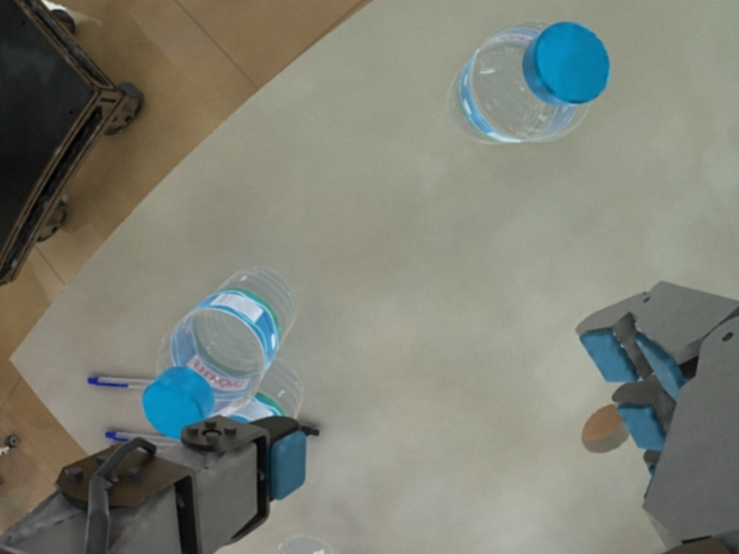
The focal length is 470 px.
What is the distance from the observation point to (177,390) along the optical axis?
0.605 ft

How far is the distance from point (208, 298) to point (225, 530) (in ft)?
0.55

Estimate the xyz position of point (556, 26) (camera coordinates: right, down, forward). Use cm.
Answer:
(6.7, -8.9, 14.0)

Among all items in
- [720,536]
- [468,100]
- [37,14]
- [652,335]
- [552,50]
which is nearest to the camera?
[720,536]

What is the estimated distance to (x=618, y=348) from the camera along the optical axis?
0.14 metres

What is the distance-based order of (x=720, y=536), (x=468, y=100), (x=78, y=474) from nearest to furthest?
(x=720, y=536) → (x=78, y=474) → (x=468, y=100)

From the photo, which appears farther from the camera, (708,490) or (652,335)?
(652,335)

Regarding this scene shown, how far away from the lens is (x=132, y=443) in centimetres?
9.5

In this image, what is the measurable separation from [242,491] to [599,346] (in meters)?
0.13

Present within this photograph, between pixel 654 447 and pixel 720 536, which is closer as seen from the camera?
pixel 720 536

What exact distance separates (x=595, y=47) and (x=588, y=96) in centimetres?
1.9

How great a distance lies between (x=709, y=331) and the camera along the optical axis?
8.7 cm

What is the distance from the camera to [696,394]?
0.07 meters

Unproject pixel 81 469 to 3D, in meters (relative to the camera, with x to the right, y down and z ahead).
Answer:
(-0.065, 0.044, 0.086)

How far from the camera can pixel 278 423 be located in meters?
0.16

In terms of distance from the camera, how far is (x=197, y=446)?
0.389 feet

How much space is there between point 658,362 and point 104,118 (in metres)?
0.96

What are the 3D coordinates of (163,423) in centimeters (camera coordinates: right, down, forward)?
(-9.3, 6.7, 19.0)

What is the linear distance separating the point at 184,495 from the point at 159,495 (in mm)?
12

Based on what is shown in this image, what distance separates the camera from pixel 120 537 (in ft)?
0.23

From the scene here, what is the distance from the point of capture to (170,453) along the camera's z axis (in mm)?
116

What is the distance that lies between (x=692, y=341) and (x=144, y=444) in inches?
5.20

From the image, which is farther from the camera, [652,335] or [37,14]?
[37,14]
